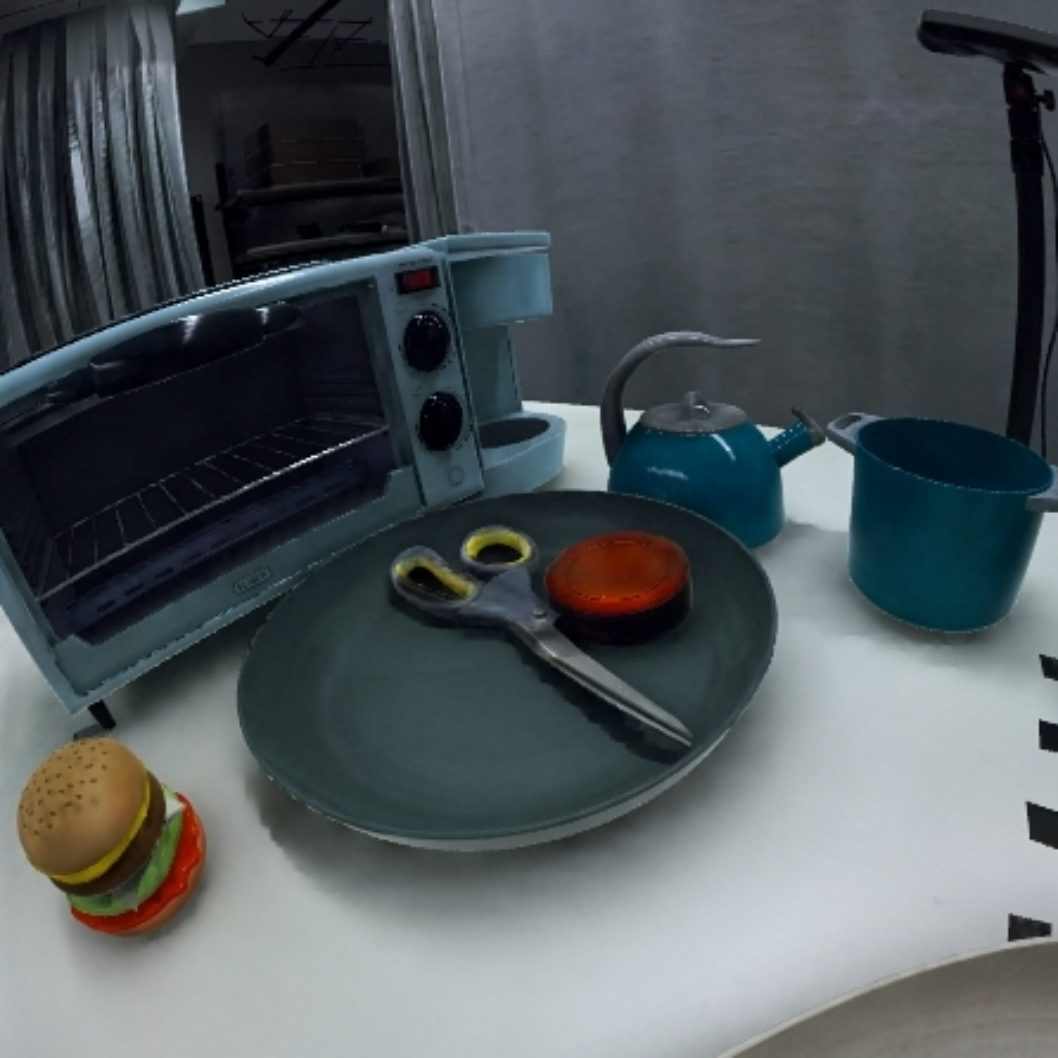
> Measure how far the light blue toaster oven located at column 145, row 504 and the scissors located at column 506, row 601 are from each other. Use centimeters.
Straight line: 19.8 cm.
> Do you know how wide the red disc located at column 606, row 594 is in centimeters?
6.8 cm
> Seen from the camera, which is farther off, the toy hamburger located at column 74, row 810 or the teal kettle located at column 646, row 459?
That would be the teal kettle.
